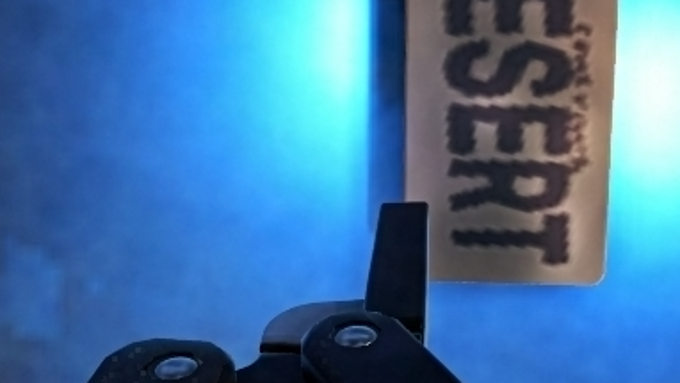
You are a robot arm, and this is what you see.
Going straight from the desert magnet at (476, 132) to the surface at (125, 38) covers 2.9in.
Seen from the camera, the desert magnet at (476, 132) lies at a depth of 8.9in.
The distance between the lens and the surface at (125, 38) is 9.1in.
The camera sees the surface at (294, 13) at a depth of 8.9in.
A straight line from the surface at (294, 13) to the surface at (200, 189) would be 1.8in long.
